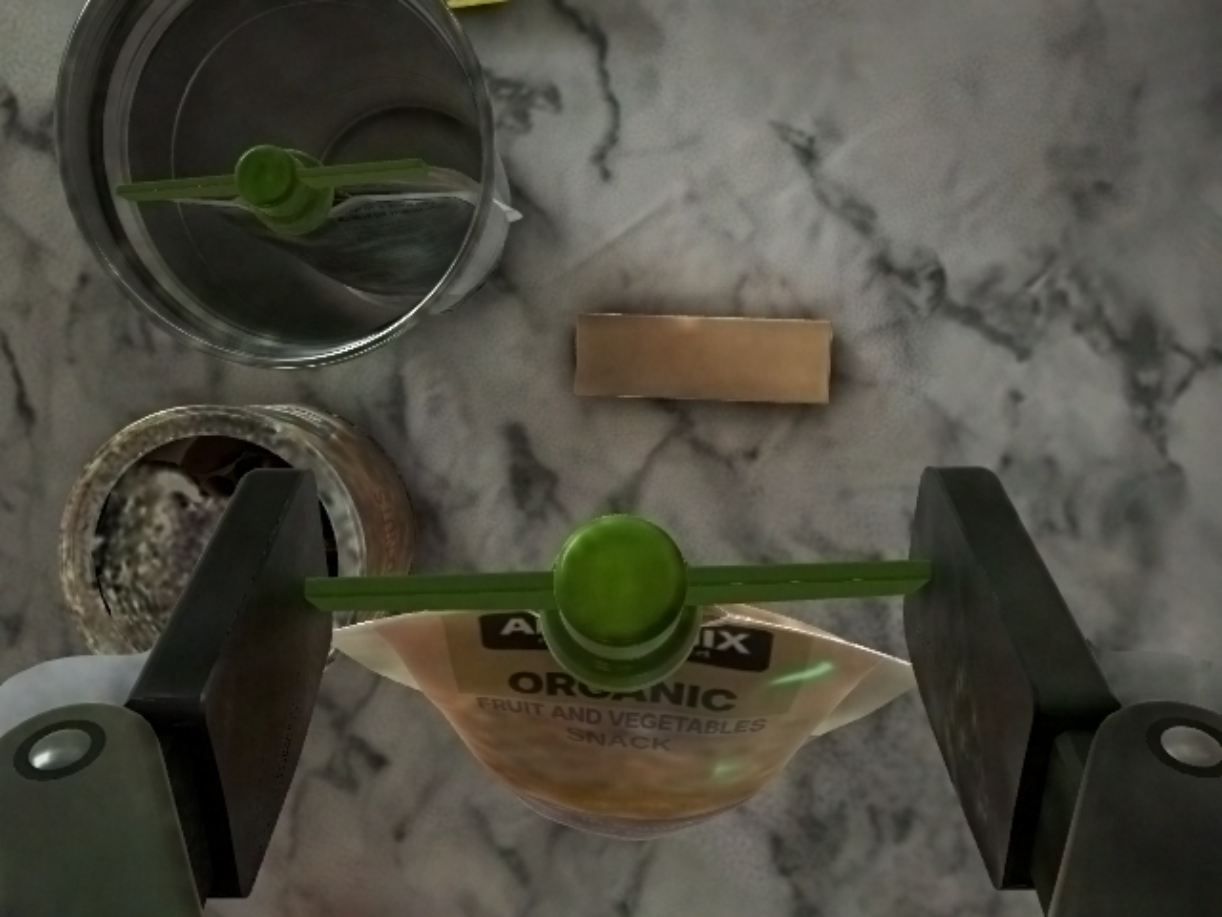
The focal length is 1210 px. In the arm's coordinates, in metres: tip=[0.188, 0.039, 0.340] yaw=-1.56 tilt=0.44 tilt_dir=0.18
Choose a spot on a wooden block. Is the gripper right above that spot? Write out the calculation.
Wooden block: at (692, 350)
Going straight down, the gripper lands at: (678, 412)
Gap right in the picture ≈ 0.004 m
Gap up in the picture ≈ 0.020 m
Picture right, in the arm's axes = (cos(yaw), sin(yaw)) = (cos(-1.56), sin(-1.56)) = (0.011, -1.000)
Picture up, in the arm's axes = (-sin(yaw), cos(yaw)) = (1.000, 0.011)
Move = gap right × picture right + gap up × picture up = 0.004 × (0.011, -1.000) + 0.020 × (1.000, 0.011) = (0.020, -0.004) m
Goal = tip + move = (0.188, 0.039) + (0.020, -0.004) = (0.208, 0.035) m
Distance to move = √(0.020² + (-0.004)²) = 0.02040 m
Lined up (within 0.02 m)? 0.02040 ≥ 0.02, so no
